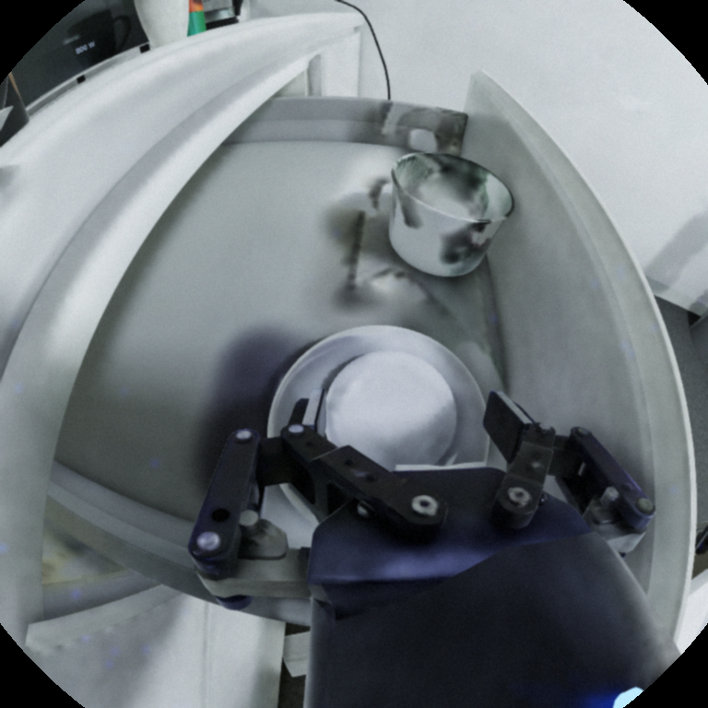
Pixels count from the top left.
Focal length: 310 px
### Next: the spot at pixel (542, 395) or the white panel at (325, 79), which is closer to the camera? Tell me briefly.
the spot at pixel (542, 395)

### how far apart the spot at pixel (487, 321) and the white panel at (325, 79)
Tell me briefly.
45.4 centimeters

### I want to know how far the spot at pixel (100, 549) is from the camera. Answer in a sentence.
I'd estimate 10.0 centimeters.

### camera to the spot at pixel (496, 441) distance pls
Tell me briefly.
Somewhere near 13.8 centimeters.

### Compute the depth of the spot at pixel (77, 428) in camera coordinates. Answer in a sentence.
I'd say 18.9 centimeters.

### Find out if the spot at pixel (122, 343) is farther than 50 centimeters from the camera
No

